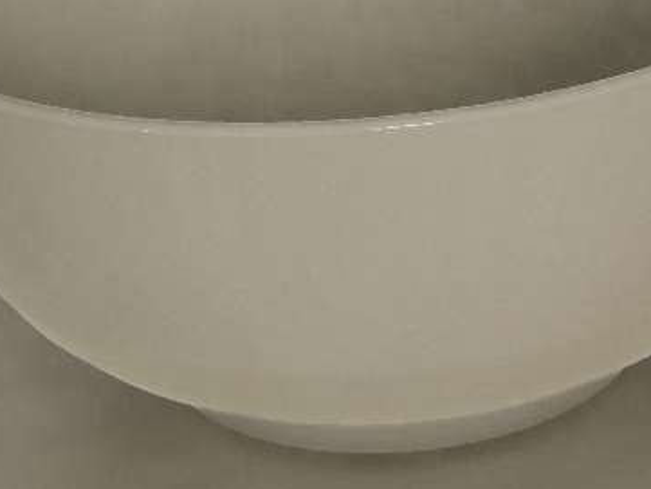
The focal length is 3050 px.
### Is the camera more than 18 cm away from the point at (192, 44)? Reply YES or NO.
YES

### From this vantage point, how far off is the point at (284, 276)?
Approximately 30.8 cm.

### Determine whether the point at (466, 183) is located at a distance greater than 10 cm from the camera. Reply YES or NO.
YES

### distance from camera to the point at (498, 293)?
Estimated at 31.1 cm.

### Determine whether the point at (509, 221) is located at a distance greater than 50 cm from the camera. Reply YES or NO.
NO

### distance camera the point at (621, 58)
The depth is 39.4 cm.

